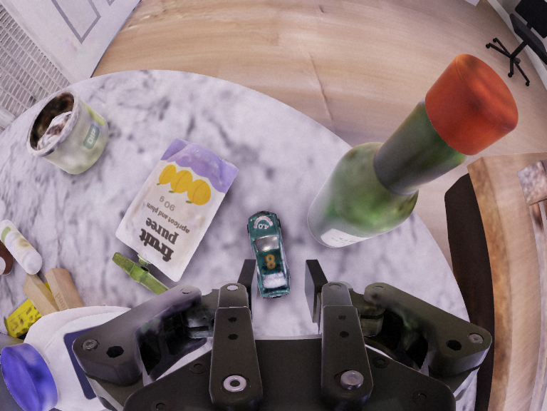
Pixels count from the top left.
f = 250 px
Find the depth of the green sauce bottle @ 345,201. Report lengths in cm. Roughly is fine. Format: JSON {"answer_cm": 11}
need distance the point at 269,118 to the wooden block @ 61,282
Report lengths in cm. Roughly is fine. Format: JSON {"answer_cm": 27}
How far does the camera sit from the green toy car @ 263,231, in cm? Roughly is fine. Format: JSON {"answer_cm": 19}
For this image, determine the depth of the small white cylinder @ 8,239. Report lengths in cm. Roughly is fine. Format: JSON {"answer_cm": 17}
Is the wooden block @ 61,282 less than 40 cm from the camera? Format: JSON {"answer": true}
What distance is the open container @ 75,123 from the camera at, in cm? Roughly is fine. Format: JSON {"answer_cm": 17}
